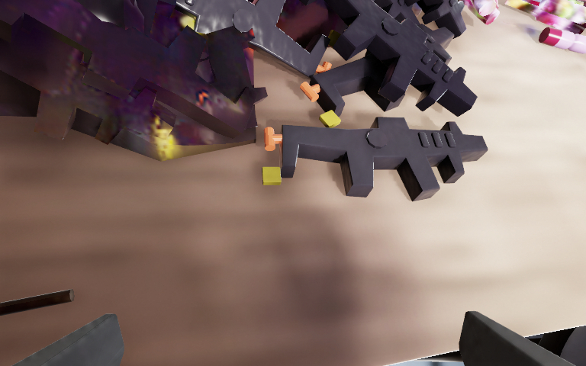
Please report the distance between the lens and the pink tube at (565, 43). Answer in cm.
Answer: 24.3
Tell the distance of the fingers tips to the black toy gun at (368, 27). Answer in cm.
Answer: 14.3
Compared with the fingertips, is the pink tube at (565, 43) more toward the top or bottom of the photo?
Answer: top
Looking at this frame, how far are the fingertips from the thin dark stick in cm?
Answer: 8.2
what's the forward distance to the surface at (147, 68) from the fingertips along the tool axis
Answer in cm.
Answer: 6.3
